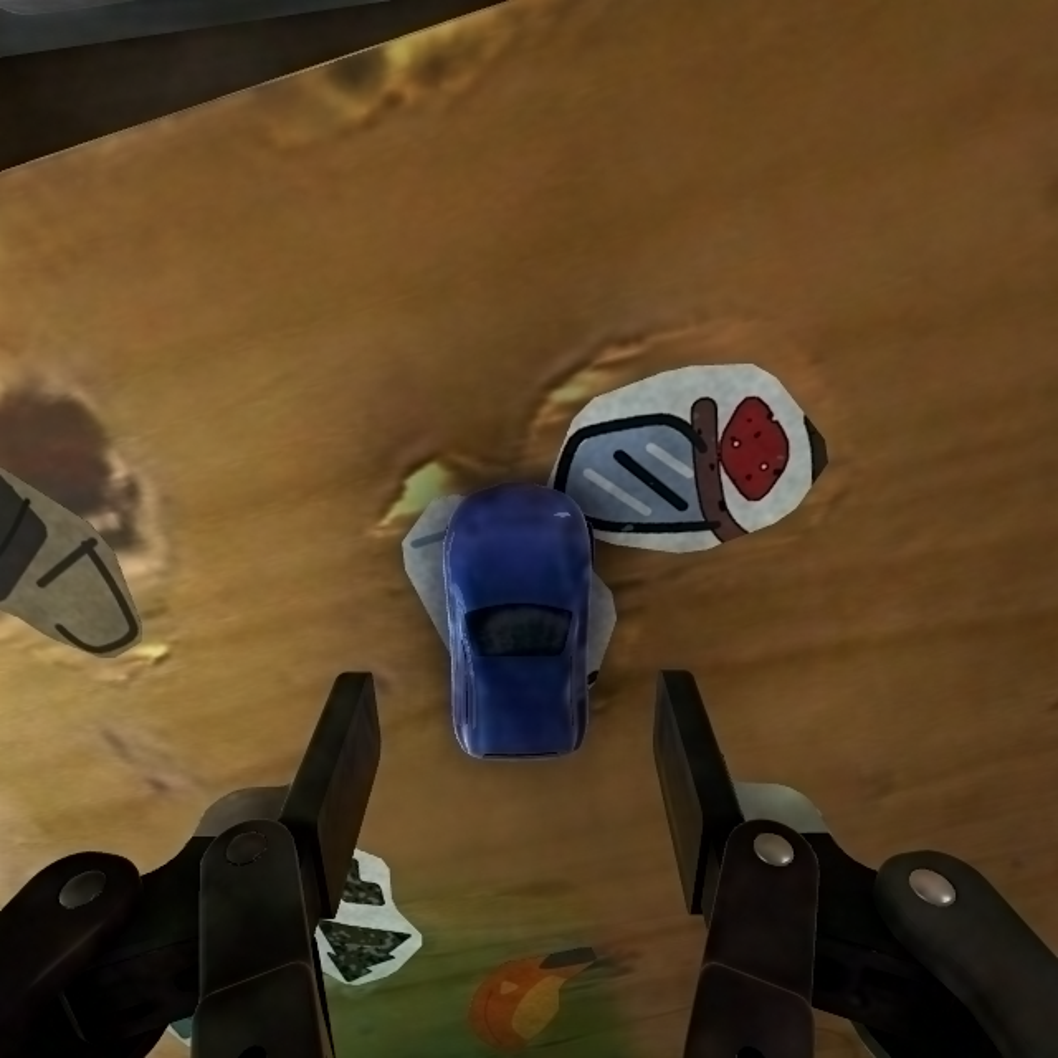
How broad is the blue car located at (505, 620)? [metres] 0.030 metres.
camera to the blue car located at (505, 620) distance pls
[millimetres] 145 millimetres.
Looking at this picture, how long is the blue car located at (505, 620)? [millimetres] 63 millimetres.
